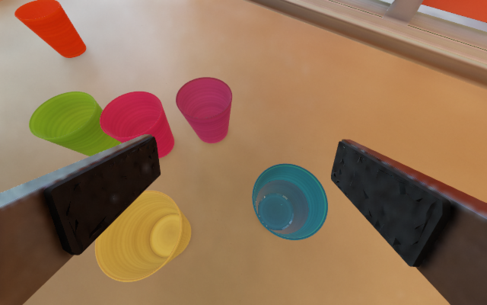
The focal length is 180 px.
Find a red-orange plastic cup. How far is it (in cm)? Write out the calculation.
Pixel: (36, 16)
Opposite edges: (43, 39), (65, 12)
Size in pixels = √((65 - 43)² + (39 - 12)²) = 35 px
Real size ≈ 7.0 cm
Distance = focal length · real size / size in pixels = 180 · 7.0 / 35 = 36.0 cm
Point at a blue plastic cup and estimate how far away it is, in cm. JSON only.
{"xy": [294, 212], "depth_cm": 20.5}
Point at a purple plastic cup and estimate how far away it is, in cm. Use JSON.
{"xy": [210, 108], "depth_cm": 30.0}
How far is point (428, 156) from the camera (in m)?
0.292
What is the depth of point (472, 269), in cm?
3.8
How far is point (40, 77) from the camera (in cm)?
36.5
